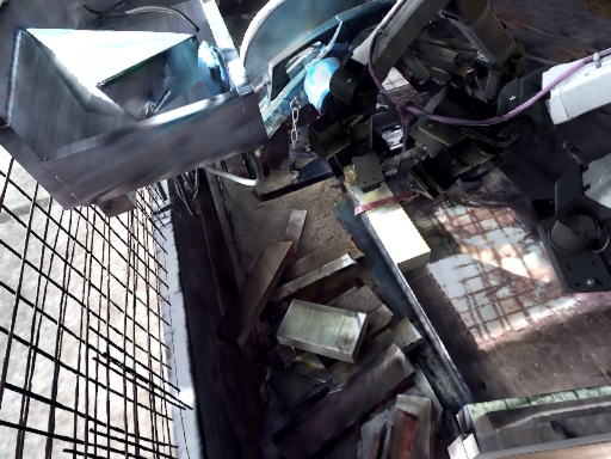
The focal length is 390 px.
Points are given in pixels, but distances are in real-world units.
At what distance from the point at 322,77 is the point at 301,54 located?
0.12m

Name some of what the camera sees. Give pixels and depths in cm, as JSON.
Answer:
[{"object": "offcut stick", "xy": [307, 282], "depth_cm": 69.1}, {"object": "pale wooden block", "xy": [400, 239], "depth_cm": 75.0}, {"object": "long wooden board", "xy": [271, 262], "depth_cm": 72.3}, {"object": "offcut board", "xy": [412, 427], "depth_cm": 55.3}]

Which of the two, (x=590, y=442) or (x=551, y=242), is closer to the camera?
(x=590, y=442)

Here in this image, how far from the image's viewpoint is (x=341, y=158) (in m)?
0.81

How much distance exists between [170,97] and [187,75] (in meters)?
0.03

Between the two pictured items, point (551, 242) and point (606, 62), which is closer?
point (606, 62)

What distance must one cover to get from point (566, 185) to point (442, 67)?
122.7 centimetres

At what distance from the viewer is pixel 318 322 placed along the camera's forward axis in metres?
0.63

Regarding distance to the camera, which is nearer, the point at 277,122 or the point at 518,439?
the point at 518,439

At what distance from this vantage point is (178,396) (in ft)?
1.44

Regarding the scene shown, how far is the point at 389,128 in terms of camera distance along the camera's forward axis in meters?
1.02

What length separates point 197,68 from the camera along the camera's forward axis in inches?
13.69

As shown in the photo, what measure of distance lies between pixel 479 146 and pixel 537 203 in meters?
0.28

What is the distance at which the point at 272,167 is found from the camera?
0.98 metres

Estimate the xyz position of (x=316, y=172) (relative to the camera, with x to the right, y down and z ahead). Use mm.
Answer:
(28, -141, 966)

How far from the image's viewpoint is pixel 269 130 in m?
0.92

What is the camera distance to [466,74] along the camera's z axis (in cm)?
156.0

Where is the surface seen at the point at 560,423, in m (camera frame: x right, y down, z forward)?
(0.265, 0.202, 0.403)
